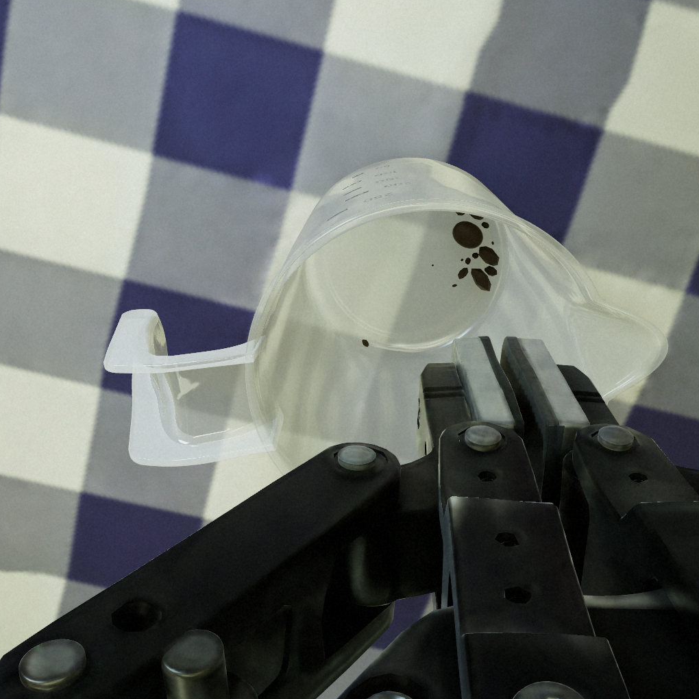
Hey, which is nearer the camera, point <487, 692> or point <96, 334>?
Answer:
Looking at point <487, 692> and point <96, 334>, what sits nearer the lens is point <487, 692>.
Would point <160, 612> be farther from the viewpoint than point <144, 254>? Return a boolean.
Answer:
False
Need the closer of point <663, 314> and point <444, 571> to the camera.
Answer:
Depth-wise, of point <663, 314> and point <444, 571>, the nearer is point <444, 571>.
Work out how far point <687, 357> is from the camera's viewpoint.
Answer:
The distance between the lens and point <687, 357> is 296mm.
